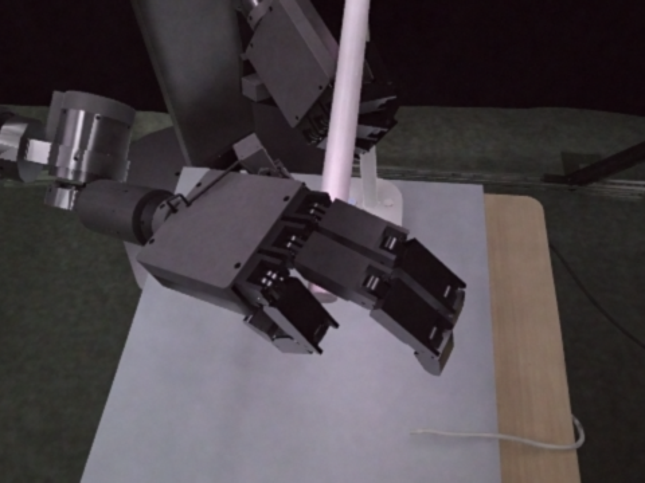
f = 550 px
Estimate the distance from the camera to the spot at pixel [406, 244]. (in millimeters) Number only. 362
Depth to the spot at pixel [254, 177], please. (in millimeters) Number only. 408
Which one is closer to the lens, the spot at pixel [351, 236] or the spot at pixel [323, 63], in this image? spot at pixel [351, 236]
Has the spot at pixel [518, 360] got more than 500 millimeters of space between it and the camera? yes
